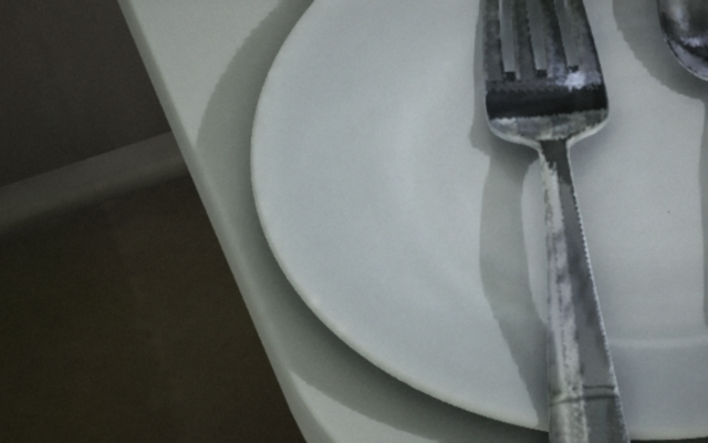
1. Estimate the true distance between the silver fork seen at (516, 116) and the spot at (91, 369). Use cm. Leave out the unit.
98.8
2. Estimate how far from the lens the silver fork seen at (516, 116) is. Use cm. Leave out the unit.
55.0
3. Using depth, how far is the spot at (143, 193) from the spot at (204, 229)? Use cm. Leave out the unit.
5.5
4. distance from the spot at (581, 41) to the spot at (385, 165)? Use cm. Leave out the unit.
5.6
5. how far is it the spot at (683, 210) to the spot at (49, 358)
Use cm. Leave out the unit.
102.8
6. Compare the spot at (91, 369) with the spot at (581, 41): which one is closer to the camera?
spot at (581, 41)
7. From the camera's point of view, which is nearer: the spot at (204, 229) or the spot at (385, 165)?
spot at (385, 165)
